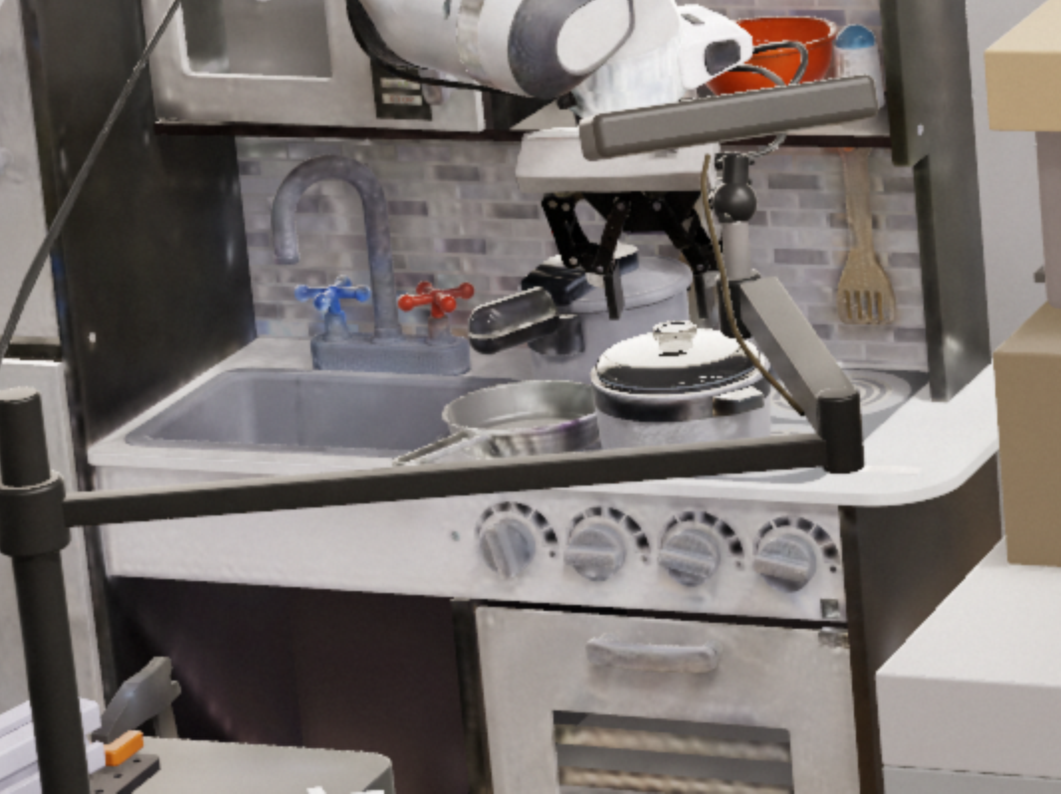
Across, is the hob knob at (512, 544) bigger than 8 centimeters? (Y/N)
Answer: N
Could you estimate how far the blue tap handle at (333, 307) is from the camera? No need to be exact. Answer in a sentence.
Answer: Relative to the camera, the blue tap handle at (333, 307) sits at a depth of 382 centimeters.
